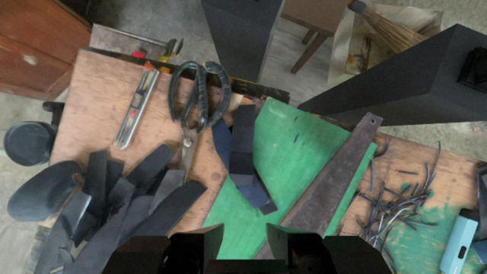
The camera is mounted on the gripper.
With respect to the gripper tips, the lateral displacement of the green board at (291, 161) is 86mm to the right.
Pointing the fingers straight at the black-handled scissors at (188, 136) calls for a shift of 101mm to the left and 119mm up.
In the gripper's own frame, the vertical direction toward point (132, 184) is up.
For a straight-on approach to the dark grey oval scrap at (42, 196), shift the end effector 310mm to the left and 24mm up.
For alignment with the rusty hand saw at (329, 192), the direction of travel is right.
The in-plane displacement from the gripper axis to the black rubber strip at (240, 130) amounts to 7mm to the left and 130mm up.
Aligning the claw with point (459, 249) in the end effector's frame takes 391mm to the right and 85mm down.
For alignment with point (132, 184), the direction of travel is left.
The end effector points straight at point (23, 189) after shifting 331mm to the left and 37mm up.
